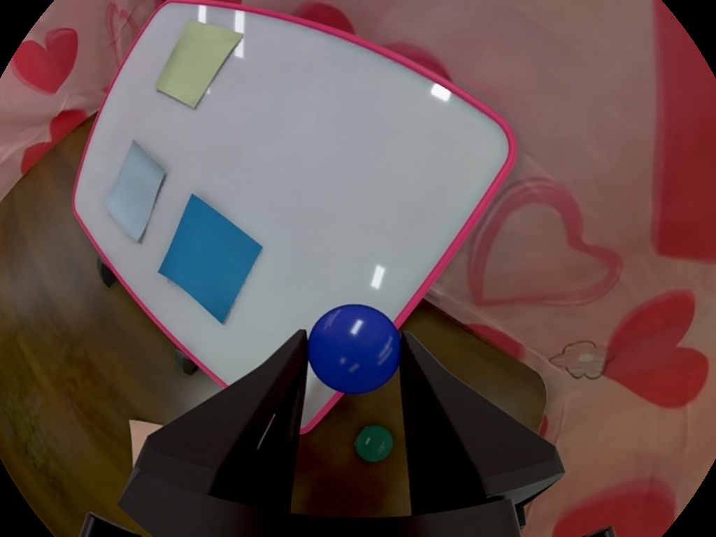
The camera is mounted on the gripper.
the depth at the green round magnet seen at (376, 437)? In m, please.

about 0.241 m

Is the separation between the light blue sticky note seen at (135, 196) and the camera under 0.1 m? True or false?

false

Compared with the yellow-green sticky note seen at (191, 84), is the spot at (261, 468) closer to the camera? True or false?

true

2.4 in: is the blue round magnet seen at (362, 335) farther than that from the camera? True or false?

true

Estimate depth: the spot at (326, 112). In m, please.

about 0.164 m

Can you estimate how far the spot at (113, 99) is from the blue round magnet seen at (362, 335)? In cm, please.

about 37.4 cm

